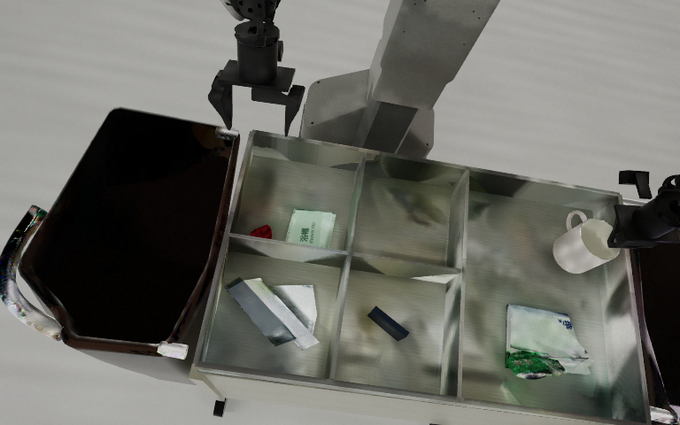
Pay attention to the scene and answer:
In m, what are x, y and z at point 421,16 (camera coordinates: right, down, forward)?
(0.169, -0.405, 1.006)

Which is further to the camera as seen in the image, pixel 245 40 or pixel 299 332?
pixel 299 332

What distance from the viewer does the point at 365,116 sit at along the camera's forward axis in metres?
1.496

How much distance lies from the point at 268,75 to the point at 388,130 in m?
0.761

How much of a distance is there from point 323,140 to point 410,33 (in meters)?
0.765

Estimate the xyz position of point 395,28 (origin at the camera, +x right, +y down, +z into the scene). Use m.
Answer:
(0.119, -0.394, 1.045)

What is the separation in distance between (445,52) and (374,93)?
0.222 m

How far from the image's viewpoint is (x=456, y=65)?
112.3 centimetres

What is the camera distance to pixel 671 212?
0.770 meters

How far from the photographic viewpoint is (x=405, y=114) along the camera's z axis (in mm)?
1340

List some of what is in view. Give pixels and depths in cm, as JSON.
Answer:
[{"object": "small dark box", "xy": [398, 333], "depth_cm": 84.5}, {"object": "tissue pack", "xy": [535, 328], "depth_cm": 89.9}, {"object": "green packet", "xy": [520, 359], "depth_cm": 86.0}, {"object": "white mug", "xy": [574, 245], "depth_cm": 90.7}, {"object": "long dark slim box", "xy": [256, 308], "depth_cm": 84.1}]

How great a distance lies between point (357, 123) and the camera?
5.574 ft

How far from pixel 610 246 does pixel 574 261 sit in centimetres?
7.0

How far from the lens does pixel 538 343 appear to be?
0.878 meters

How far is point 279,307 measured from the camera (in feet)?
2.830

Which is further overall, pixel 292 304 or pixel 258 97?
pixel 292 304

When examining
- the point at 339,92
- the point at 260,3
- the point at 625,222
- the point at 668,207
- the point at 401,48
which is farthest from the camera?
the point at 339,92

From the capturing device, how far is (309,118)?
5.681 feet
